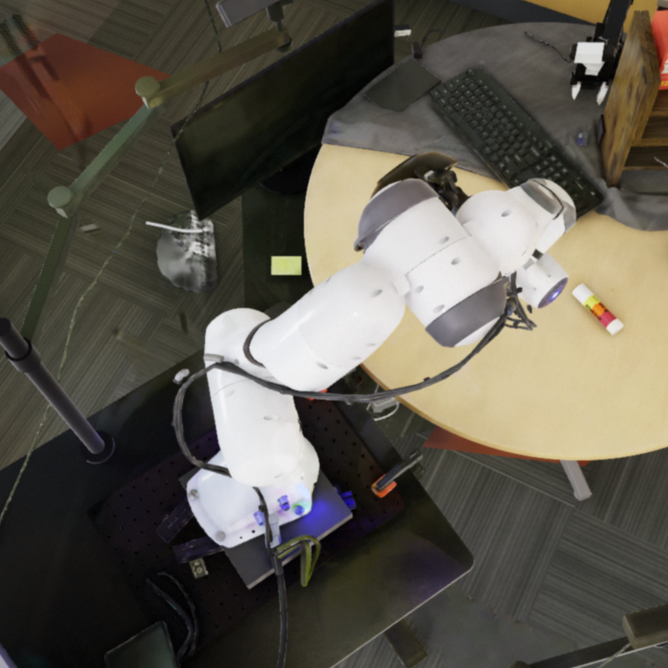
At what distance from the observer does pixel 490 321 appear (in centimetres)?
117.0

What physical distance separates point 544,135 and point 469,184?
0.19m

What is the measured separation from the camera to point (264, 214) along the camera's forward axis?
7.723 feet

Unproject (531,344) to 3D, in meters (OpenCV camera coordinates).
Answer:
(0.381, 0.020, 1.904)

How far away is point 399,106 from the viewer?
7.069 ft

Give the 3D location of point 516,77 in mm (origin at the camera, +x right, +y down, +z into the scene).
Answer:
(405, -569, 2179)

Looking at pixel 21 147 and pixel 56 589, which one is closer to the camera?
pixel 56 589

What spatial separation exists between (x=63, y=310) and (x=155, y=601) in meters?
1.38

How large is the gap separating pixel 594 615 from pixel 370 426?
0.99m

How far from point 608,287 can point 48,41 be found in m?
2.18

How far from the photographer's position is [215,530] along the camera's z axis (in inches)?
63.51

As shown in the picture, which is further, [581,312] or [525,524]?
[525,524]

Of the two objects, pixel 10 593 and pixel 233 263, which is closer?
pixel 10 593

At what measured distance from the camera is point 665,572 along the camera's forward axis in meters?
2.42

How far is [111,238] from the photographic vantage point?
2.91 meters

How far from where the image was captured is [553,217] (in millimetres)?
1395

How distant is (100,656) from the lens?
1.60 meters
